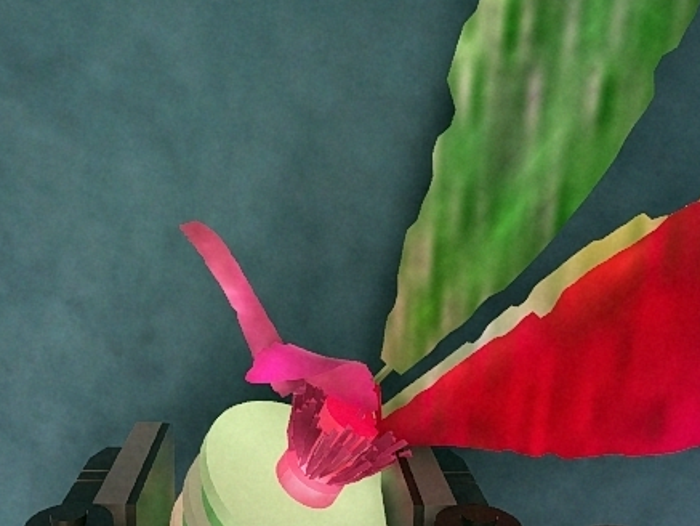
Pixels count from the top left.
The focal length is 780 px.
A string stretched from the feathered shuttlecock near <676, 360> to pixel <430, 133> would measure 5.9 cm.
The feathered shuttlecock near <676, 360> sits 11.2 cm from the camera.
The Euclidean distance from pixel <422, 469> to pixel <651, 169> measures 6.7 cm.
